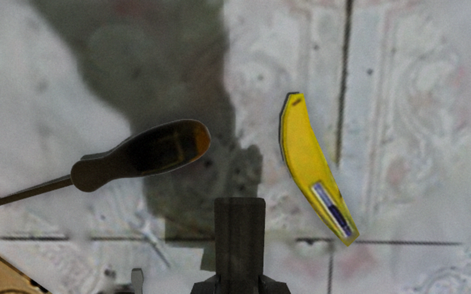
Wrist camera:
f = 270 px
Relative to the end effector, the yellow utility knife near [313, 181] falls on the right.
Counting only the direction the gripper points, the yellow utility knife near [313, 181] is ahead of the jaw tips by 0.034m.
